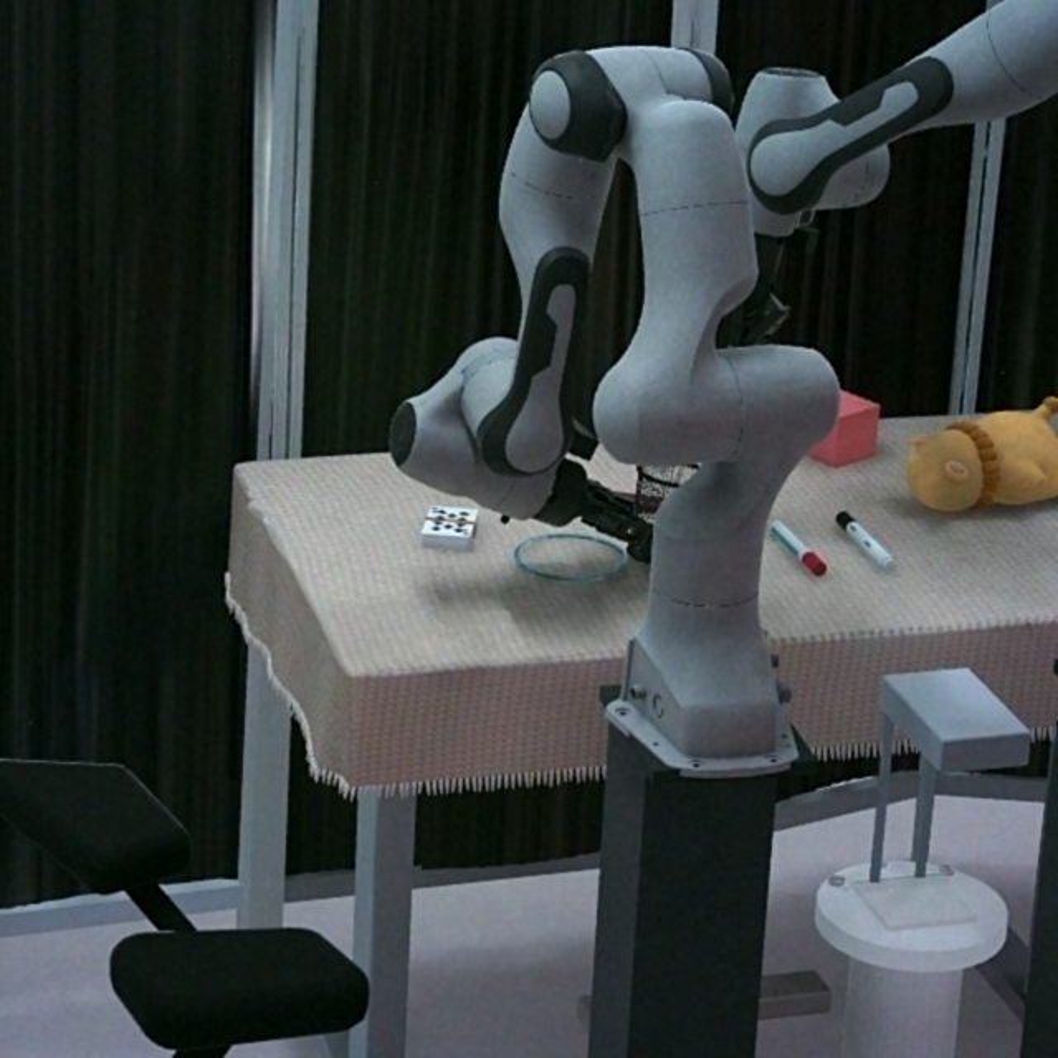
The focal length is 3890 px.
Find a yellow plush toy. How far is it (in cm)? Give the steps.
Pixel: (1000, 475)
Endpoints: (977, 420), (998, 502)
Span in the image = √((998 - 977)² + (502 - 420)²) = 85 px
Physical span ≈ 9.9 cm
Distance = focal length × physical span / span in the image = 3890 × 9.9 / 85 = 453.1 cm
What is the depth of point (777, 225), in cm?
424.2
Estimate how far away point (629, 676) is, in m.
3.946
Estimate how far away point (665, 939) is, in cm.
398.6
